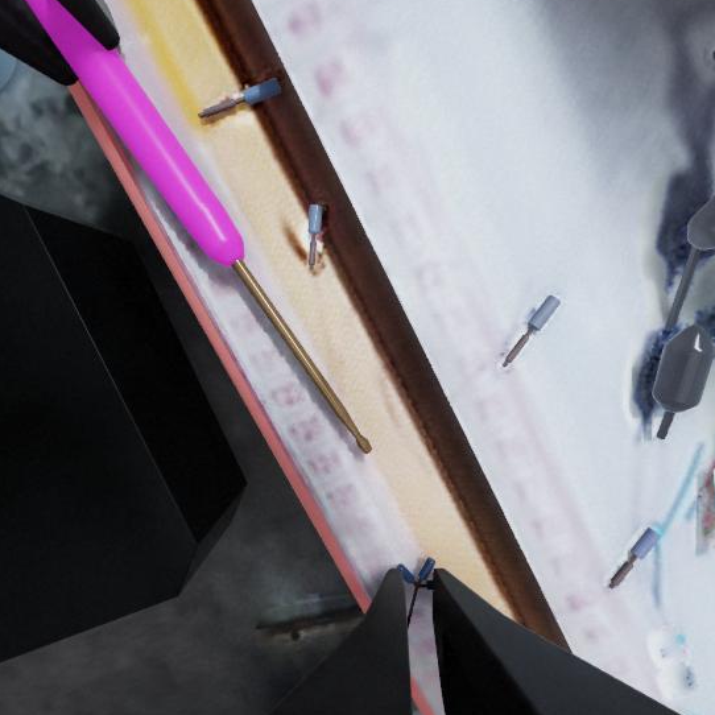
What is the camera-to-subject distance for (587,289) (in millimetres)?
76

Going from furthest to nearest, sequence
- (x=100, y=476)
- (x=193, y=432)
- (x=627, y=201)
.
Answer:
(x=193, y=432)
(x=100, y=476)
(x=627, y=201)

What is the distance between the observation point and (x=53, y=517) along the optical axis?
1.749ft

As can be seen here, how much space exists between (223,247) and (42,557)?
2.245ft

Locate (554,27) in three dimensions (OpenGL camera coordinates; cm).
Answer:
(3.7, 6.1, -7.2)

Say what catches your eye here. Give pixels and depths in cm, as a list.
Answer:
- small connector (641, 545): 7.8 cm

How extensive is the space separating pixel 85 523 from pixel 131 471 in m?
0.102

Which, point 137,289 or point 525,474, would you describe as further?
point 137,289

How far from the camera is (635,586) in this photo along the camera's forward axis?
0.081 m

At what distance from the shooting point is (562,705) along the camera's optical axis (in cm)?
3.8

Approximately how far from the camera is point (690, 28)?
0.233ft

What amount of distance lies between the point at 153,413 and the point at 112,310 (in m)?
0.159

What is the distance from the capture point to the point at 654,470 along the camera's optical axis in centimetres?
7.8

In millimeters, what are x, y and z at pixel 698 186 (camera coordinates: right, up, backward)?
(67, 33, -73)

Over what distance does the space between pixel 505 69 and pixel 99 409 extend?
1.925ft

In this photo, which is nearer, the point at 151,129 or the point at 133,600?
the point at 151,129

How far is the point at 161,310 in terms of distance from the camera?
70.0 cm

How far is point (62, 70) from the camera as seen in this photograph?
8.0cm
